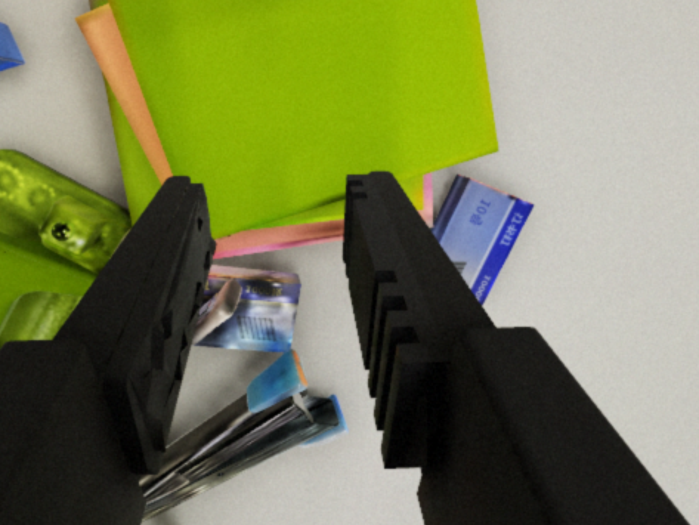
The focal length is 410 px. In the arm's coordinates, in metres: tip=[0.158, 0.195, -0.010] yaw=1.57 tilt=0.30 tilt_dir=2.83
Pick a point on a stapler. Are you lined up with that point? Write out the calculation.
Stapler: at (272, 420)
Spot straight below the gripper: (265, 169)
Gap right in the picture ≈ -0.001 m
Gap up in the picture ≈ -0.097 m
Picture right, in the arm's axes = (cos(yaw), sin(yaw)) = (cos(1.57), sin(1.57)) = (0.001, 1.000)
Picture up, in the arm's axes = (-sin(yaw), cos(yaw)) = (-1.000, 0.001)
Move = gap right · picture right + gap up · picture up = -0.001 · (0.001, 1.000) + (-0.097) · (-1.000, 0.001) = (0.097, -0.001) m
New position = tip + move = (0.158, 0.195) + (0.097, -0.001) = (0.255, 0.194) m
Length of the move = √(0.097² + (-0.001)²) = 0.097 m
Lined up (within 0.02 m)? 0.097 ≥ 0.02, so no
